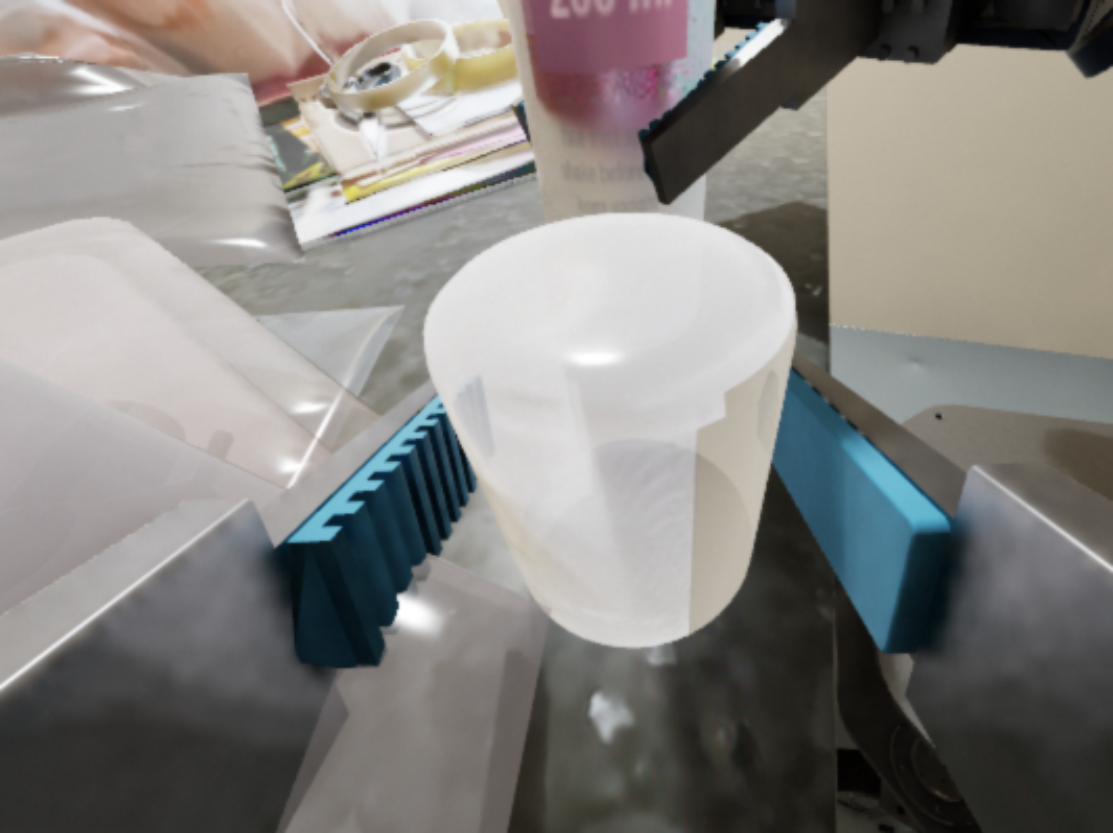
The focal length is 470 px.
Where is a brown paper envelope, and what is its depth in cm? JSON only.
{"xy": [395, 124], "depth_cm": 31.0}
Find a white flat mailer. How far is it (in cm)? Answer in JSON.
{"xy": [312, 224], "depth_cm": 25.0}
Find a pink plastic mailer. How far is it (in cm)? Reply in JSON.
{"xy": [433, 149], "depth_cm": 29.0}
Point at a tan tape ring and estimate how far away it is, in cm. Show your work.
Position in the image: (422, 28)
Edge pixels: (332, 97), (453, 36)
Apparent size = sqrt((453 - 332)**2 + (97 - 36)**2) = 136 px
Real size ~ 8.9 cm
Distance from the camera = focal length * real size / apparent size = 470 * 8.9 / 136 = 30.8 cm
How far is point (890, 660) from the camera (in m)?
0.454
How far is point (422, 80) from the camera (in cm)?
30.1
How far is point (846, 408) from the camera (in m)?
0.060
